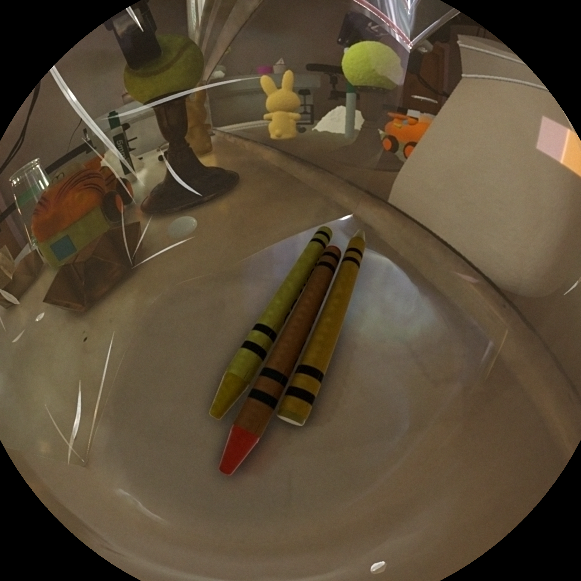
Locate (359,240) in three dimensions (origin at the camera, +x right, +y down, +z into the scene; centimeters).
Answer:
(3.0, -2.1, 9.2)

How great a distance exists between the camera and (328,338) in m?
0.06

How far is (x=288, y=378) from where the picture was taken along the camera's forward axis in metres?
0.06

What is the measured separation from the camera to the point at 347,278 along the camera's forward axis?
0.250 ft

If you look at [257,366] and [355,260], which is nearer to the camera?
[257,366]

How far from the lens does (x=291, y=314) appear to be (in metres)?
0.07

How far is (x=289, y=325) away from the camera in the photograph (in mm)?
64

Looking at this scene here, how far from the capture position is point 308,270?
8.2 centimetres

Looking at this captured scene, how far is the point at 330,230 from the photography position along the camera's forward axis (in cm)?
10.0

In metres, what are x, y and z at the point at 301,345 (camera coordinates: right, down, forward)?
(0.003, 0.015, 0.061)

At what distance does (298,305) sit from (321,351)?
0.02m

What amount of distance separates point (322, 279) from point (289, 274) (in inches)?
0.46

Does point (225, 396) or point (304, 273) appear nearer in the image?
point (225, 396)

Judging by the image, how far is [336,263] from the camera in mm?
85

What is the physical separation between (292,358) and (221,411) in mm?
23

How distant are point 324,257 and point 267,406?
0.06 m

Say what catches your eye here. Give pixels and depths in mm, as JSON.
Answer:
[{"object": "red-tipped crayon", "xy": [318, 286], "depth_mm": 74}, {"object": "golden crayon", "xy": [302, 406], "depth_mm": 48}, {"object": "yellow-green crayon", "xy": [262, 336], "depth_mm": 62}]
